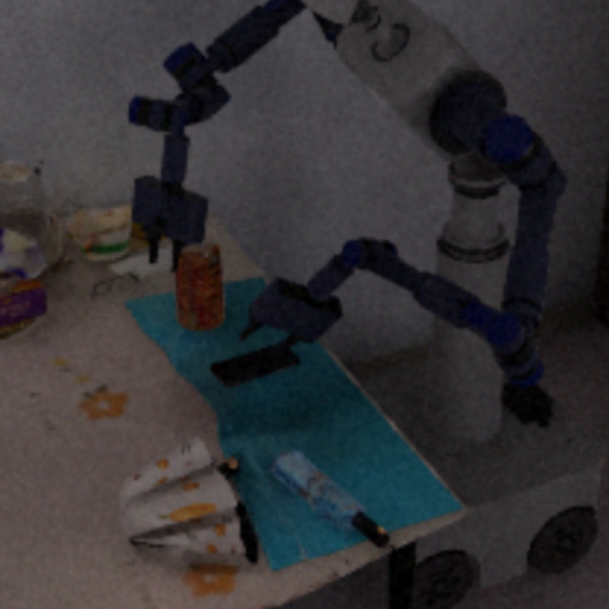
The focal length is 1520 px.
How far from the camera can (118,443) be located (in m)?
2.862

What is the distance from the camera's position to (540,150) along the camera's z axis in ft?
8.816

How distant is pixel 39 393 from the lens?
118.11 inches

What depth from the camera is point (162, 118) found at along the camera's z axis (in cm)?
282.6

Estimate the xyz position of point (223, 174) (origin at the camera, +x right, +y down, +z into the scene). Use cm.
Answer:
(-19.4, -31.5, 374.8)

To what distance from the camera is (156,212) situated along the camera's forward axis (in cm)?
290.8

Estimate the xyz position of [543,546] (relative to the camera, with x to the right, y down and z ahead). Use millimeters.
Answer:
(560, 567, 3506)

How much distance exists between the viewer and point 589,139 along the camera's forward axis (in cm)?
420.4

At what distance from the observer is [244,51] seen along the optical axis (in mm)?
3192

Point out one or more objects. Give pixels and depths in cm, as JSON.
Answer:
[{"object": "blue folded umbrella", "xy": [297, 478], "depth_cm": 268.1}, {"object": "white duck print umbrella", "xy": [180, 525], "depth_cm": 257.2}, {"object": "white bowl", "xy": [98, 226], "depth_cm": 348.6}]

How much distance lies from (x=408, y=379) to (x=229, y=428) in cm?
94.7

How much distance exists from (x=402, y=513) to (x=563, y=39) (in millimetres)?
1773

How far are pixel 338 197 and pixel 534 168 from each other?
4.203ft

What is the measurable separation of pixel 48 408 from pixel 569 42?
5.969 feet

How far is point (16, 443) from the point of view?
286.7 centimetres
